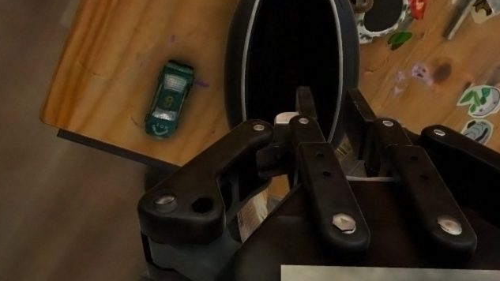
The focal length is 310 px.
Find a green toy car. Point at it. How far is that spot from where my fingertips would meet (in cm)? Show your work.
Where the fingertips would meet: at (325, 103), depth ≈ 17.4 cm
Green toy car: at (167, 113), depth ≈ 26.0 cm
Forward = object depth − fingertip depth = 26.0 − 17.4 = 8.6 cm
Right of the fingertips ≈ -11.6 cm
Down from the fingertips ≈ 1.0 cm
Total distance = √(forward² + right² + down²) = √(8.6² + (-11.6)² + 1.0²) = 14.5 cm
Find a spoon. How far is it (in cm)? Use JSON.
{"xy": [457, 16], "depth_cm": 29.3}
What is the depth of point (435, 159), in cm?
12.1
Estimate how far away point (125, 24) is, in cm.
24.2
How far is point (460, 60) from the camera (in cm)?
31.9
